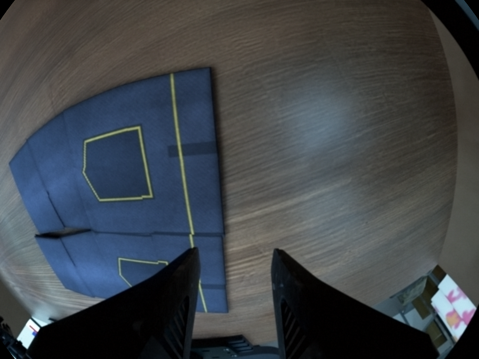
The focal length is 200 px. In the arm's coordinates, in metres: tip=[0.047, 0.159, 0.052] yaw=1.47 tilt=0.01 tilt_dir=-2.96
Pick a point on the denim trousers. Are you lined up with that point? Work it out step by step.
Denim trousers: at (132, 169)
Spot straight below the gripper: (237, 192)
Offset right in the picture ≈ -0.093 m
Offset up in the picture ≈ 0.021 m
Picture right, in the arm's axes = (cos(yaw), sin(yaw)) = (cos(1.47), sin(1.47)) = (0.101, 0.995)
Picture up, in the arm's axes = (-sin(yaw), cos(yaw)) = (-0.995, 0.101)
Move = offset right · picture right + offset up · picture up = -0.093 · (0.101, 0.995) + 0.021 · (-0.995, 0.101) = (-0.030, -0.090) m
New position = tip + move = (0.047, 0.159) + (-0.030, -0.090) = (0.017, 0.069) m
Distance to move = √((-0.030)² + (-0.090)²) = 0.095 m
Lined up (within 0.02 m)? 0.095 ≥ 0.02, so no
